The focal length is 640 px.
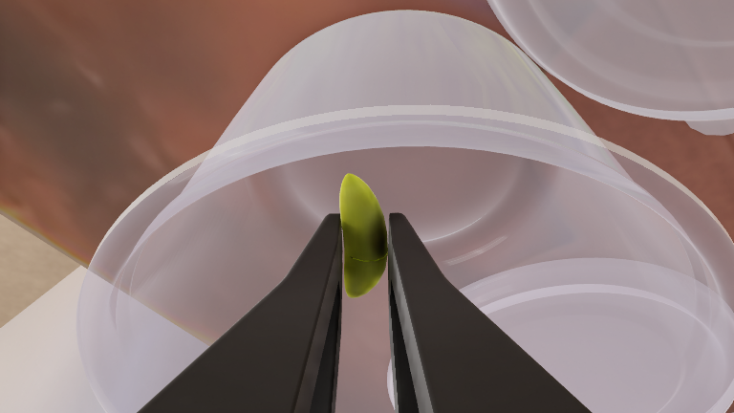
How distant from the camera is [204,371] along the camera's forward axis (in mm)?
81

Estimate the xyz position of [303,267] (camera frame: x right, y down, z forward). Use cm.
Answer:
(-1.1, 1.1, 11.1)

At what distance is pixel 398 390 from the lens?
0.407 feet

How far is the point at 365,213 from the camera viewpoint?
0.130 m

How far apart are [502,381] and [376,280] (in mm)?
68

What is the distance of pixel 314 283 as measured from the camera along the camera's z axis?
105 mm

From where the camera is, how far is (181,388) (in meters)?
0.078

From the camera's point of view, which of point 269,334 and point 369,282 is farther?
point 369,282

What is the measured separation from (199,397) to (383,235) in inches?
2.62

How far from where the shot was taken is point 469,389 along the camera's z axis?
7.7 cm

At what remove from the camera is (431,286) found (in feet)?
0.341

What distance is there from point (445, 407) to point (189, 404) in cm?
3.0

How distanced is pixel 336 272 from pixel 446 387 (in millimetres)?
48

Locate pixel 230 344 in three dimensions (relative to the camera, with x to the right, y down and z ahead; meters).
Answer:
(-0.019, 0.019, 0.087)

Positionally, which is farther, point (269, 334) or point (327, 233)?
point (327, 233)

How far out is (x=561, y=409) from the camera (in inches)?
2.91

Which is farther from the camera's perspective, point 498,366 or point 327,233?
point 327,233
